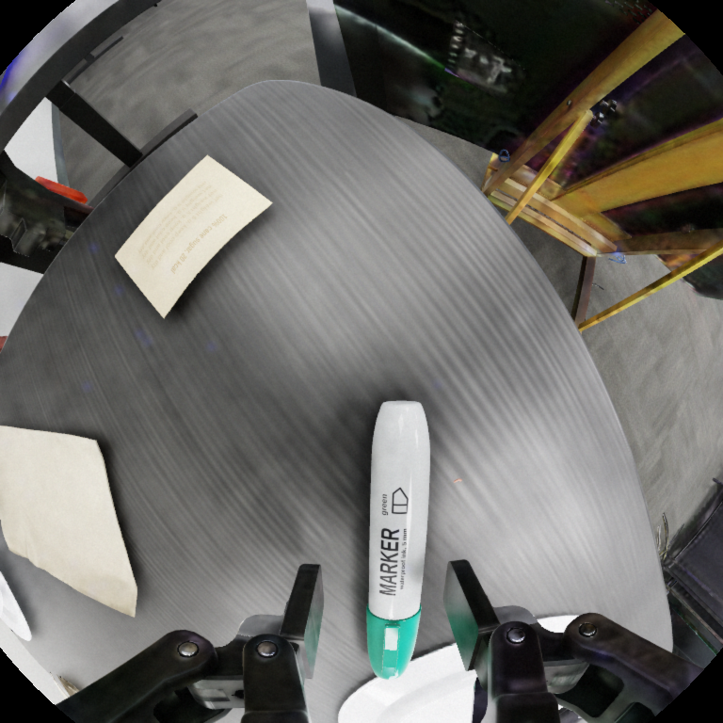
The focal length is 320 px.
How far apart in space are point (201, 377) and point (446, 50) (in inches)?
26.90

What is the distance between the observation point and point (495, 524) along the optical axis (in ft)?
0.366

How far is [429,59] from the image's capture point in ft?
1.387

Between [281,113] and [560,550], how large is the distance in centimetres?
24.6

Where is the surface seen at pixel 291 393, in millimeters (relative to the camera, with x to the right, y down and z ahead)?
(-26, 12, 114)

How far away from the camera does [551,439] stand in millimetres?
112

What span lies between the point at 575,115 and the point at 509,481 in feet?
1.971

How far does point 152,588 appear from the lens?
0.369ft

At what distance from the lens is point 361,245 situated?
11.5 cm

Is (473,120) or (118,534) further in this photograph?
(473,120)

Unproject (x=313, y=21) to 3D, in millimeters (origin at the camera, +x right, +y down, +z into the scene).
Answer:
(-125, -874, 470)

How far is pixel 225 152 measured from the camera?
0.382ft

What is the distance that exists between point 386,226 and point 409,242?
11mm

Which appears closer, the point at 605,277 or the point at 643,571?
the point at 643,571

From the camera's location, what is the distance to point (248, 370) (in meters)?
0.114

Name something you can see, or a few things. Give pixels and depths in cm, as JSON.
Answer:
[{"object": "green marker", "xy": [398, 542], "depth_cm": 9.4}, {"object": "cane sugar packet", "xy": [190, 206], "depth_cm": 10.7}, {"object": "brown napkin", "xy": [81, 524], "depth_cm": 11.1}]

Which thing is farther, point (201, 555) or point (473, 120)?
point (473, 120)

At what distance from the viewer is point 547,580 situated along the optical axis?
110 millimetres
